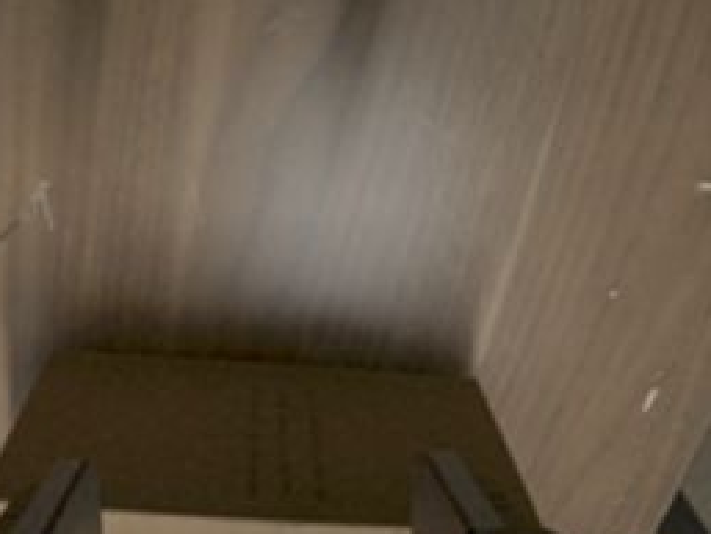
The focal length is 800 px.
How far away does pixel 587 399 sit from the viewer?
0.293m

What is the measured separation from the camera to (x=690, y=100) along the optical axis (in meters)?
0.254

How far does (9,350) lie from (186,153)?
0.094 metres

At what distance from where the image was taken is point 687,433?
304mm

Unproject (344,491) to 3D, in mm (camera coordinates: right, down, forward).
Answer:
(-3, 60, 208)

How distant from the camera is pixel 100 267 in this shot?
25.4 centimetres

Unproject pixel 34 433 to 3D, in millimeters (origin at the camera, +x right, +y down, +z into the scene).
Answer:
(-91, 46, 212)

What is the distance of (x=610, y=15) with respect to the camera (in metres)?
0.242

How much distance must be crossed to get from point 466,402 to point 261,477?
0.083m

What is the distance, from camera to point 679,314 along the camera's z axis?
0.930 ft

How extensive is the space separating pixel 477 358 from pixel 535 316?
0.083 ft

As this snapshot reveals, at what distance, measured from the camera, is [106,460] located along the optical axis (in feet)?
0.673

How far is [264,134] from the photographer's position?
0.803ft

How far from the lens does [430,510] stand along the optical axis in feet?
0.454

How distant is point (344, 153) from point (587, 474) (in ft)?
0.532

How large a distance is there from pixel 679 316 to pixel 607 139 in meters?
0.075

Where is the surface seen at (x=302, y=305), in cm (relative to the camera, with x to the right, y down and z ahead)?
(-1.8, 1.3, 26.7)
